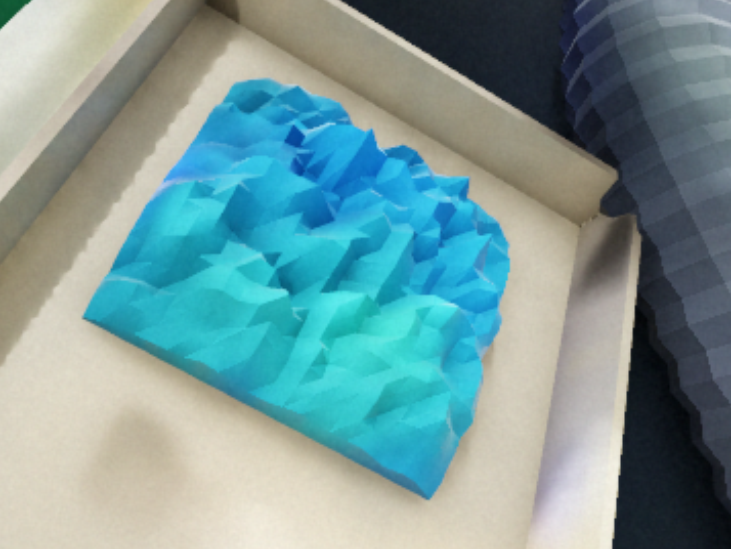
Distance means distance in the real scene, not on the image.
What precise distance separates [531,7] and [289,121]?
0.21m

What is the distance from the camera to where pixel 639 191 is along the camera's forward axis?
243mm

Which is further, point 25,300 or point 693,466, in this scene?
point 693,466

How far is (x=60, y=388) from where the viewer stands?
6.26 inches

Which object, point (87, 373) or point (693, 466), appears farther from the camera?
point (693, 466)

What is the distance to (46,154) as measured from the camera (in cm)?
15.5

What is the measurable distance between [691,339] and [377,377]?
0.12 metres

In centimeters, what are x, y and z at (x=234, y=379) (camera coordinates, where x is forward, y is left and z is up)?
(16.8, 3.7, -3.0)

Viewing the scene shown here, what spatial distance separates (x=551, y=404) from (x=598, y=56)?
0.473 ft

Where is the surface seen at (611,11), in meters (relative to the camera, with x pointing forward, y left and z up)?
(0.265, -0.101, 0.109)

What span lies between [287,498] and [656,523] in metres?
0.14

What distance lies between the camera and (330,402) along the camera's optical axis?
0.561ft

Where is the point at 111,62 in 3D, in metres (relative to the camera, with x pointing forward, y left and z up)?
(0.172, 0.075, 0.063)

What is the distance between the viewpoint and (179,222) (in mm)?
163

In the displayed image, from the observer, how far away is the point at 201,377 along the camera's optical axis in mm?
175

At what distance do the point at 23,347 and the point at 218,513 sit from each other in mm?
71

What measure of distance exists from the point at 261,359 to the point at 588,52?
0.20 m

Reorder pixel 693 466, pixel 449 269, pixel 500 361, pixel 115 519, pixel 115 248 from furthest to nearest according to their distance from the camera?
pixel 693 466
pixel 500 361
pixel 449 269
pixel 115 248
pixel 115 519

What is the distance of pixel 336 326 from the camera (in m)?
0.18

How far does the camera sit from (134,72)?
19.4cm

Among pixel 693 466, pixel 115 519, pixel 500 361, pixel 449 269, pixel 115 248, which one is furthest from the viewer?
pixel 693 466

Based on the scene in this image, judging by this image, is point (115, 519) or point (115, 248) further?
point (115, 248)

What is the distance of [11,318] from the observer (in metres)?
0.16
